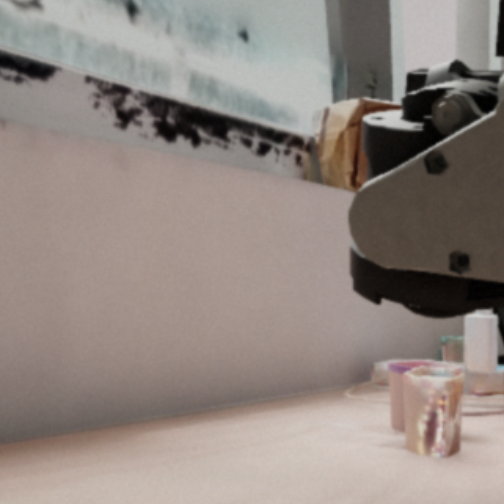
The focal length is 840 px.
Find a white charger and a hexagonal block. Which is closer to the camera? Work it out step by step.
White charger: at (482, 355), depth ≈ 84.8 cm
Hexagonal block: at (424, 432), depth ≈ 53.5 cm
Comparison: 53.5 < 84.8
Closer to the camera: hexagonal block
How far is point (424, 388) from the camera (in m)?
0.535
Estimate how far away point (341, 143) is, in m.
1.008
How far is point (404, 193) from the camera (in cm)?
25.2
